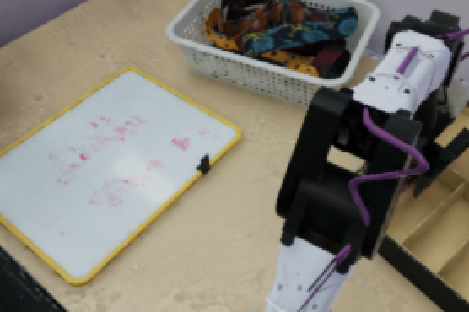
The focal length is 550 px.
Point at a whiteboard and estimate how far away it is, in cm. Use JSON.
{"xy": [152, 132], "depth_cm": 94.6}
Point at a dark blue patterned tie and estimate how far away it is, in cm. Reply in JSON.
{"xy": [341, 27], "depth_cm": 104.2}
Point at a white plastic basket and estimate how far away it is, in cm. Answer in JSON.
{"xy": [176, 29], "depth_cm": 101.9}
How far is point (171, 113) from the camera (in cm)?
98.0
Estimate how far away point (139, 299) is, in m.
0.735
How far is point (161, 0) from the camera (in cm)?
125.2
